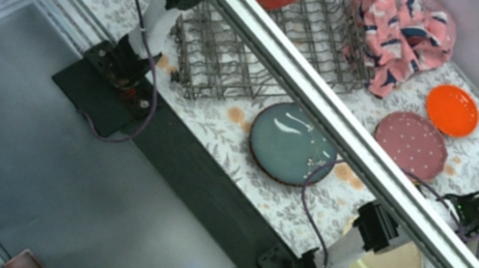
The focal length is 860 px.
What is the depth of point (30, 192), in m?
1.78
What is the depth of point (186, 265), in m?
1.84
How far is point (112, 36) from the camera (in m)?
1.99
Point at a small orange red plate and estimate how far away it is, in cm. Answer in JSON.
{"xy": [460, 117], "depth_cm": 226.8}
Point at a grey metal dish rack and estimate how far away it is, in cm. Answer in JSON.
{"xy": [359, 31], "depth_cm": 216.0}
